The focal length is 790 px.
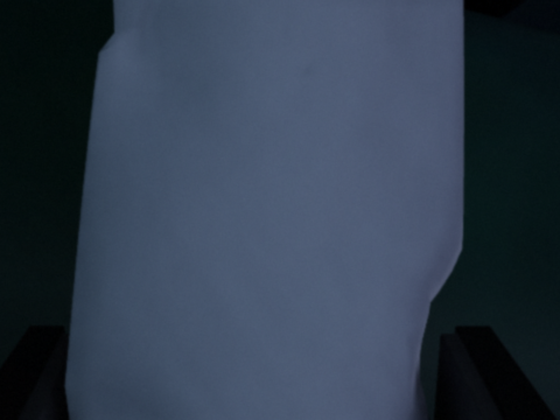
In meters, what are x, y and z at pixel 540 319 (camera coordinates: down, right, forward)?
(0.036, 0.085, 0.263)

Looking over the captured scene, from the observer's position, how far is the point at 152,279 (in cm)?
11.4

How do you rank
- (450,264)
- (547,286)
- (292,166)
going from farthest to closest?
(547,286), (450,264), (292,166)

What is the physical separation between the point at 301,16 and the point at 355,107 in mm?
15

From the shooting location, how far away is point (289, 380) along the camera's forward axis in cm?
11.0

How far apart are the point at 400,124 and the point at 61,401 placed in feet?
0.238

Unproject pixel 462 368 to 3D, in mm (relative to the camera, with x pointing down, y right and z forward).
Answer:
(27, 31, 136)

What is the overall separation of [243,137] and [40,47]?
149 mm

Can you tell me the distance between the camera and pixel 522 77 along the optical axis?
0.272 metres

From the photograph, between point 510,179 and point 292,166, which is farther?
point 510,179

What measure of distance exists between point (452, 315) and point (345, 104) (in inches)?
6.13

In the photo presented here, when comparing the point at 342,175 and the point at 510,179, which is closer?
the point at 342,175

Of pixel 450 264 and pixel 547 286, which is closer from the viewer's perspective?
pixel 450 264

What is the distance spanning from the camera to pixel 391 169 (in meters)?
0.119

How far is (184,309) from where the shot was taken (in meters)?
0.112

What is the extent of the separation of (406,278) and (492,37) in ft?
0.581

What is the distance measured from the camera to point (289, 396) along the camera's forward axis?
0.361 feet

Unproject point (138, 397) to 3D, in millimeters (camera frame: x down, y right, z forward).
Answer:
(27, -21, 116)

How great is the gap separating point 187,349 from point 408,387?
3.5 cm

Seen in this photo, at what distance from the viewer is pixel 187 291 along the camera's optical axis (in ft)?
0.368

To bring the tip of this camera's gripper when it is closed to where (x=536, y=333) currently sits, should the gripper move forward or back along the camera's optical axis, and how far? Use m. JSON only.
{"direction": "forward", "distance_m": 0.110}

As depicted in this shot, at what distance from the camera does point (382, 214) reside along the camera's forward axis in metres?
0.117

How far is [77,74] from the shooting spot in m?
0.242

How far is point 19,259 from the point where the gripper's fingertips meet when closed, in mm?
110

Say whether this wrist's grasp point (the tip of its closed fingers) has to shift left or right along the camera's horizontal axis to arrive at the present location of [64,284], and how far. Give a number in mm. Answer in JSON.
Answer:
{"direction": "left", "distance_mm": 60}

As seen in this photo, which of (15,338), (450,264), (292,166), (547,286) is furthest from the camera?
(547,286)

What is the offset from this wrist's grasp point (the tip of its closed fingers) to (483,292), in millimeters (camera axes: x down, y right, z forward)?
(-9, 70, 108)
